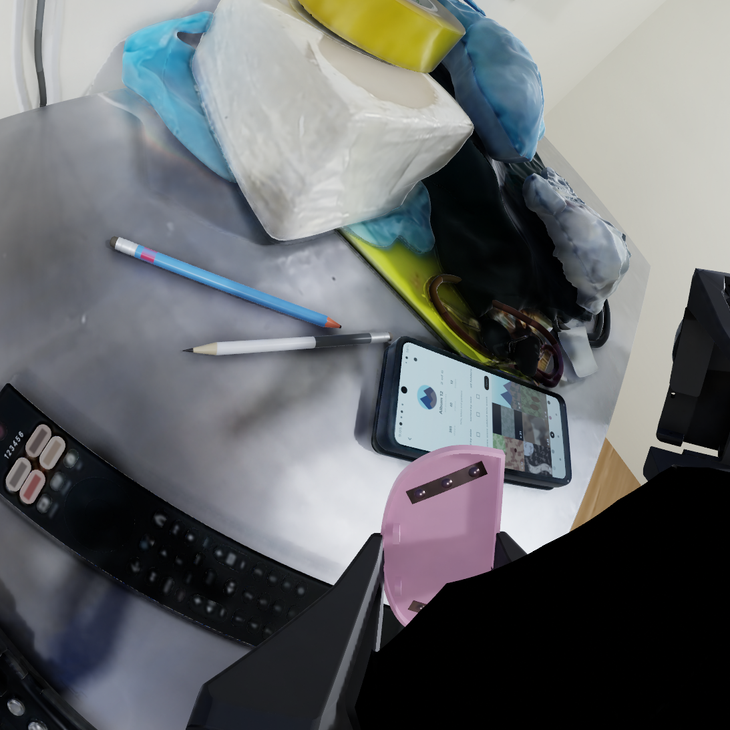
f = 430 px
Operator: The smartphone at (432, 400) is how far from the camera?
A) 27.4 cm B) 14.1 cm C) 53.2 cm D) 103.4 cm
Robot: A) 27.4 cm
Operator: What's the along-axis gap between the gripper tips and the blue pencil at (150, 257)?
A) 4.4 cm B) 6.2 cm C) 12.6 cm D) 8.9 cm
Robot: C) 12.6 cm
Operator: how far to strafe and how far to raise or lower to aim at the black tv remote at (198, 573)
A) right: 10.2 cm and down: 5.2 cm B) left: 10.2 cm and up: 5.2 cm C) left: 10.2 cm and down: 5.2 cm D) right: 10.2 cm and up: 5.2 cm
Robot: C) left: 10.2 cm and down: 5.2 cm
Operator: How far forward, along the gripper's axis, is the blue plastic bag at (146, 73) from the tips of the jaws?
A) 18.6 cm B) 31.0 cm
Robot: A) 18.6 cm
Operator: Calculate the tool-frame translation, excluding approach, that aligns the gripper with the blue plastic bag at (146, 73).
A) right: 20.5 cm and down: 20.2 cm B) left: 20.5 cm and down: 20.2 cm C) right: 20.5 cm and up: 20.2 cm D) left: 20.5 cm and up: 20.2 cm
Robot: D) left: 20.5 cm and up: 20.2 cm
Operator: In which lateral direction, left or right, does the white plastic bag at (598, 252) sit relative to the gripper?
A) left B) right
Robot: B) right
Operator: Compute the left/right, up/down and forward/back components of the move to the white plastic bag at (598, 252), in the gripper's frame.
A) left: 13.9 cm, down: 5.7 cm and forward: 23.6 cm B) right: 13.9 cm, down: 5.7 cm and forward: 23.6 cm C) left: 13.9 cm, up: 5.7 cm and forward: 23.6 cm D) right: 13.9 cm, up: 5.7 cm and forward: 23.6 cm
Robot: D) right: 13.9 cm, up: 5.7 cm and forward: 23.6 cm
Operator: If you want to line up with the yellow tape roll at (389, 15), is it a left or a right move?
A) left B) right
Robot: A) left
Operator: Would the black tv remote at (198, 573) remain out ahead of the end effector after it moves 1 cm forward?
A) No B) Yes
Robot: B) Yes
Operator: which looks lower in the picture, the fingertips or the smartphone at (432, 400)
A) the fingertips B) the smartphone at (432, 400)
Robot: A) the fingertips
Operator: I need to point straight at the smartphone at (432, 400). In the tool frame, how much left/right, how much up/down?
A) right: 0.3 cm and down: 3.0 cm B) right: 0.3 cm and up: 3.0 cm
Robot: A) right: 0.3 cm and down: 3.0 cm
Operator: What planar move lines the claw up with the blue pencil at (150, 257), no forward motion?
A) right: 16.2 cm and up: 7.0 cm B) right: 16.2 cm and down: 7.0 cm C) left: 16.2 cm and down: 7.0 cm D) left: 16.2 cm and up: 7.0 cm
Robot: D) left: 16.2 cm and up: 7.0 cm
